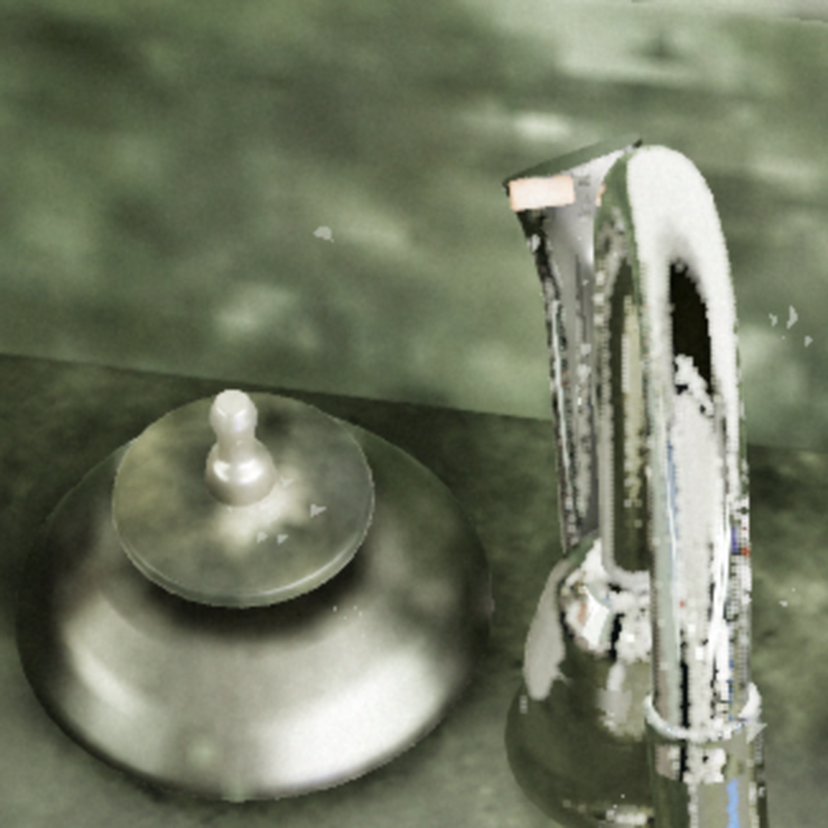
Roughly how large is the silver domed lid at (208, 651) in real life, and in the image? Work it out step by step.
Real size ≈ 7.4 cm
Endpoints: (99, 761), (407, 453)
Size in pixels = √((407 − 99)² + (761 − 453)²) = 436 px
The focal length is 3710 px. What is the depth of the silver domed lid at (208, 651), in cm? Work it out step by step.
Distance from the camera = focal length × real size ÷ size in pixels = 3710 × 7.4 ÷ 436 = 63.0 cm
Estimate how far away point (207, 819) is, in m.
0.601
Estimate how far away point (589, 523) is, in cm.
58.1
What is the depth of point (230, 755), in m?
0.597
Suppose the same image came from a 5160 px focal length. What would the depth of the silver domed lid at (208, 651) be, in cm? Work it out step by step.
Distance from the camera = focal length × real size ÷ size in pixels = 5160 × 7.4 ÷ 436 = 87.6 cm
